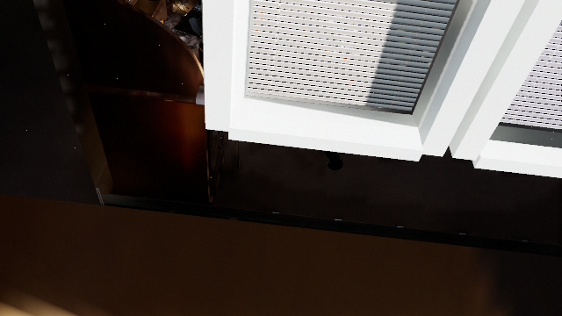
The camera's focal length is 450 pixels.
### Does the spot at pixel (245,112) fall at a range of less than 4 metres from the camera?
Yes

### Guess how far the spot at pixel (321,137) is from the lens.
In camera coordinates, the spot at pixel (321,137) has a depth of 1.63 metres.

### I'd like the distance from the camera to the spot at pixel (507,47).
The camera sees the spot at pixel (507,47) at a depth of 1.37 metres.

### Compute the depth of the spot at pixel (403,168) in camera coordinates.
The spot at pixel (403,168) has a depth from the camera of 2.67 metres.

